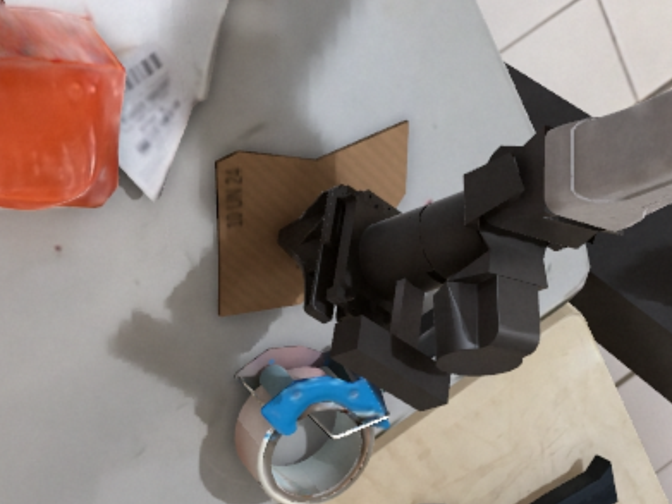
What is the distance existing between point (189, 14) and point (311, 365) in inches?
12.36

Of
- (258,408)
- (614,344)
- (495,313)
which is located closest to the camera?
(495,313)

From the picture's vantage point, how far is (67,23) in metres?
1.16

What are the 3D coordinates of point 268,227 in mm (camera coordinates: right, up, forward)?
(-50, 18, 1301)

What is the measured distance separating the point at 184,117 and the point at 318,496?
32.6 cm

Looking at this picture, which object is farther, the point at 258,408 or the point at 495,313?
the point at 258,408

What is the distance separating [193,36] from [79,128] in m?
0.11

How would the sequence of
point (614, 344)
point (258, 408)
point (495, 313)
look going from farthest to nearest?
point (614, 344)
point (258, 408)
point (495, 313)

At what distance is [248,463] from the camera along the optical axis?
1.34 metres

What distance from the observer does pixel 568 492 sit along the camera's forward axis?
1492 mm

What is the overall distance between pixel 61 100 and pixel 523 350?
340 mm

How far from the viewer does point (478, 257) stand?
1.15 metres

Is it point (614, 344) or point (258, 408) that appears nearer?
point (258, 408)

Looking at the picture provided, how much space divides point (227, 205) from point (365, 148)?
0.11 meters

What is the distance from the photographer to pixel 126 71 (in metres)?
1.20

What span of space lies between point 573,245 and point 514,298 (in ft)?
0.17

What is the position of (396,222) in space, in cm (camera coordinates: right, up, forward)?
(4.1, 2.0, 119.3)

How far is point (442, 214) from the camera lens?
3.803 ft

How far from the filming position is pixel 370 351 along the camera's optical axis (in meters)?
1.14

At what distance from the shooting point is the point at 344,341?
45.01 inches

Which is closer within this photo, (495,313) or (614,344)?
(495,313)

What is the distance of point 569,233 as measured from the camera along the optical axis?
3.635 feet

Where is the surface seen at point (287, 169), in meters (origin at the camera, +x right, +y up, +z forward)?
(-0.035, 0.061, 1.287)
